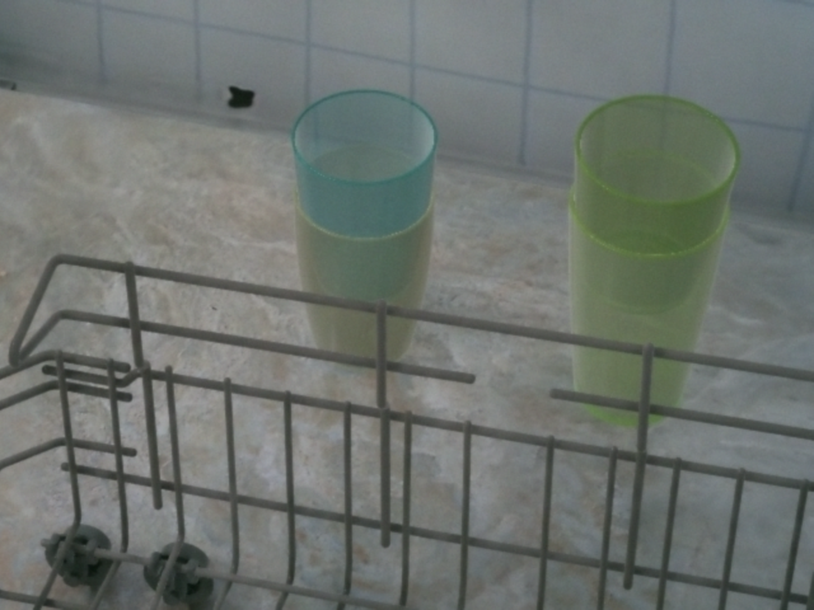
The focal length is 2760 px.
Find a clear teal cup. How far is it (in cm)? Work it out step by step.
Position in the image: (359, 150)
Opposite edges: (294, 163), (434, 163)
Span in pixels = 434 - 294 = 140 px
Real span ≈ 7.3 cm
Distance = focal length × real span / span in pixels = 2760 × 7.3 / 140 = 143.9 cm
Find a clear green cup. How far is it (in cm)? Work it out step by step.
Position in the image: (654, 142)
Opposite edges: (575, 172), (736, 176)
Span in pixels = √((736 - 575)² + (176 - 172)²) = 161 px
Real span ≈ 8.1 cm
Distance = focal length × real span / span in pixels = 2760 × 8.1 / 161 = 138.9 cm
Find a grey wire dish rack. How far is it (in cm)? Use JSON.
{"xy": [190, 581], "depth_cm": 138.0}
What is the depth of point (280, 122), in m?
1.741
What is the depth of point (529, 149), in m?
1.703
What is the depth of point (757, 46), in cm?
160.3
